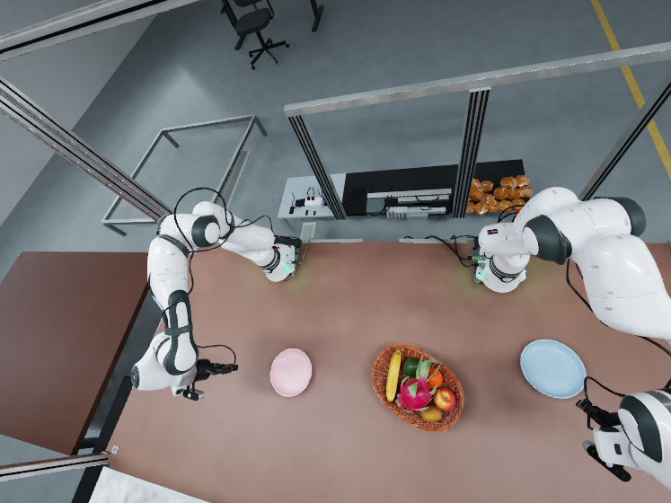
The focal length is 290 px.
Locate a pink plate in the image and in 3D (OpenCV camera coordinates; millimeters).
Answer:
(290, 369), at (-207, 537, 1343)

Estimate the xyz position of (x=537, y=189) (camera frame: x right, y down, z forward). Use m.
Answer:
(1.524, -0.466, 2.247)

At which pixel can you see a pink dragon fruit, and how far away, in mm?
(412,399), 1069 mm

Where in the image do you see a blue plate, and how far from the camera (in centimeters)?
(554, 374), 108.7 centimeters

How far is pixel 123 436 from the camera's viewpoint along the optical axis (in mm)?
1410

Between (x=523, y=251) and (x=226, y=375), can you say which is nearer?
(x=523, y=251)

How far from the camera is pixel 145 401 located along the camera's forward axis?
4.799 ft

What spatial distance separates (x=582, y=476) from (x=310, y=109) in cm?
173.4

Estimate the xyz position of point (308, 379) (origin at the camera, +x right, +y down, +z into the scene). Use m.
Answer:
(-0.121, 0.561, 1.295)

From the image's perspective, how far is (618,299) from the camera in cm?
54.9

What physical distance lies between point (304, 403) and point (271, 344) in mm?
314

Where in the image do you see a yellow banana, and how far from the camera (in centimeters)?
(394,375), 117.7 centimeters

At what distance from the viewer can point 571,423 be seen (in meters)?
1.017

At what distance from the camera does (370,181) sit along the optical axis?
2375mm

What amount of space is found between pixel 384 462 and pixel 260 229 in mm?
1014

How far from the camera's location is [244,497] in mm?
1166

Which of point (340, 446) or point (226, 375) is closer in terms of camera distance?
point (340, 446)

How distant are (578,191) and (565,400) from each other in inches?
68.80

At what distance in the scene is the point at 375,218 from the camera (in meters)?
2.507

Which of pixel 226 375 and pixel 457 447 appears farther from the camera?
pixel 226 375

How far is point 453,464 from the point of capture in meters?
1.048
